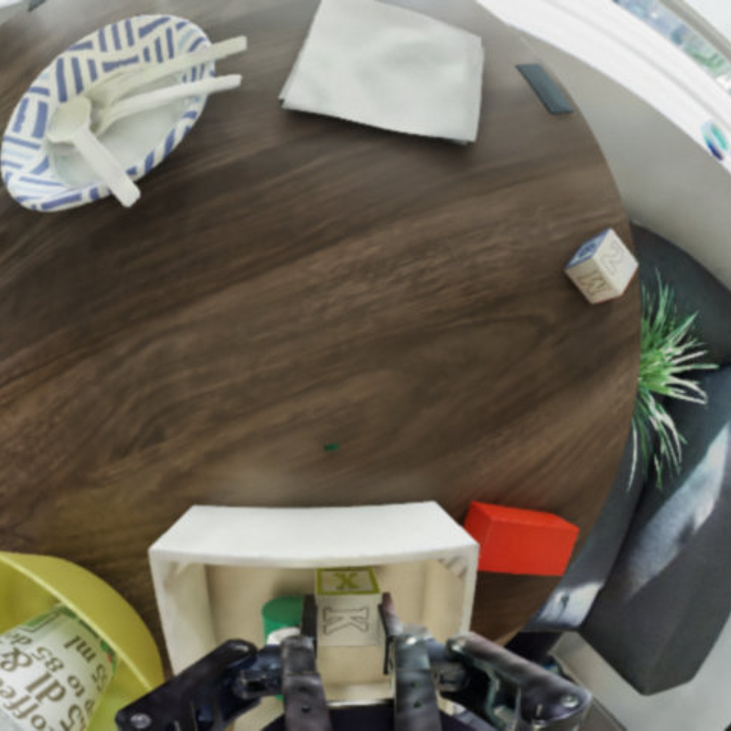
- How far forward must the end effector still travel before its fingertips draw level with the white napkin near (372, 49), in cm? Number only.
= 1.7
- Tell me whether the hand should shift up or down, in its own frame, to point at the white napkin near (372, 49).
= up
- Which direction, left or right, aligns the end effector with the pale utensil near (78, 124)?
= left
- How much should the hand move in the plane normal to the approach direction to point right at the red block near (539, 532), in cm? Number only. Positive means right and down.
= [10.0, -2.9]
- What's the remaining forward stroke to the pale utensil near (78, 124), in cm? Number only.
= 1.1
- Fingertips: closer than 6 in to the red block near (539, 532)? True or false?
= True.
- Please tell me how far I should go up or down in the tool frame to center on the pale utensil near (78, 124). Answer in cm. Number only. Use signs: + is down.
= -27.6
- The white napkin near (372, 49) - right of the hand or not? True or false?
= True.
